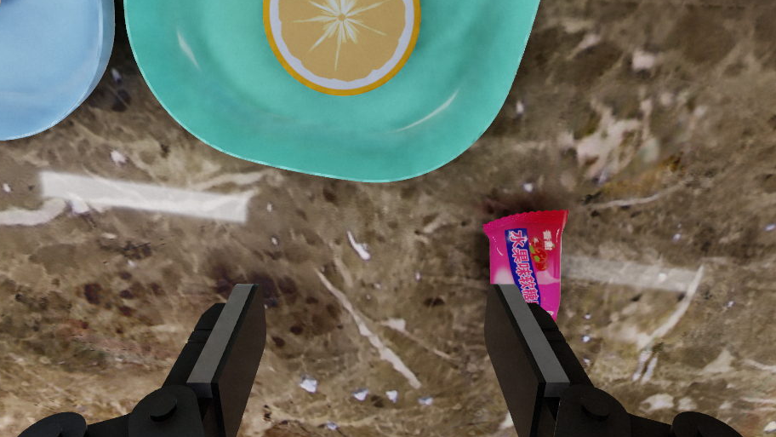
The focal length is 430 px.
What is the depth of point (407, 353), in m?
0.22
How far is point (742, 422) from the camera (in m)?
0.23
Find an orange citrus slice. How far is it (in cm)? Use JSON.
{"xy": [339, 41], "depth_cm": 13.9}
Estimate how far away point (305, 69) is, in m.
0.14
